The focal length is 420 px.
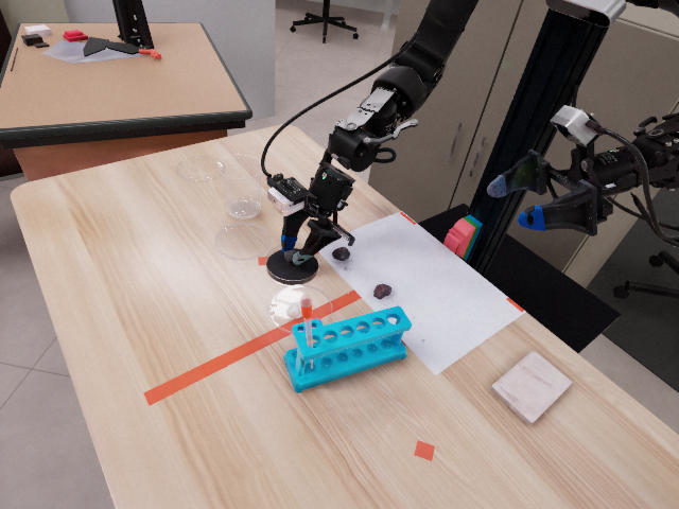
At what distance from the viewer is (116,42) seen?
1.259 meters

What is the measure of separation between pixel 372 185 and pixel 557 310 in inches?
41.79

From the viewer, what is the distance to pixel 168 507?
43.0 cm

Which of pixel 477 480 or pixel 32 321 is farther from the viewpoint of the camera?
pixel 32 321

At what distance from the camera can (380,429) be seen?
1.681 ft

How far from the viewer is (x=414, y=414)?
53.2 centimetres

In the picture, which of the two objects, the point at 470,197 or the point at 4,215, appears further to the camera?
the point at 4,215

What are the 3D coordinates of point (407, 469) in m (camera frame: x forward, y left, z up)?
(0.483, -0.078, -0.245)

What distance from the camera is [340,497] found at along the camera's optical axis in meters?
0.454

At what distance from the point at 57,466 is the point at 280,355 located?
959mm

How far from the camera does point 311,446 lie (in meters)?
0.489

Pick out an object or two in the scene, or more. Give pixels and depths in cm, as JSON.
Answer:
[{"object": "clear petri dish", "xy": [246, 249], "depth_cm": 71.2}, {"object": "clear plastic beaker", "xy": [247, 182], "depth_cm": 71.5}, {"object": "dropper", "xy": [303, 299], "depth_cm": 43.6}, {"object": "white streak plate", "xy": [525, 381], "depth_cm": 57.4}, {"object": "blue test tube rack", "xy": [387, 338], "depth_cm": 59.3}]

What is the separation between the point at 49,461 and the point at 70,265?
0.801 meters

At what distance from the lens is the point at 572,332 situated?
0.953 m

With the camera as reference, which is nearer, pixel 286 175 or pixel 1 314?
pixel 286 175

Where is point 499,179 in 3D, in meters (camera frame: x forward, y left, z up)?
(0.584, -0.220, 0.103)

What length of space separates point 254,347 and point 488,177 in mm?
478

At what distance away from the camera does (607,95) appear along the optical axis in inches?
40.00
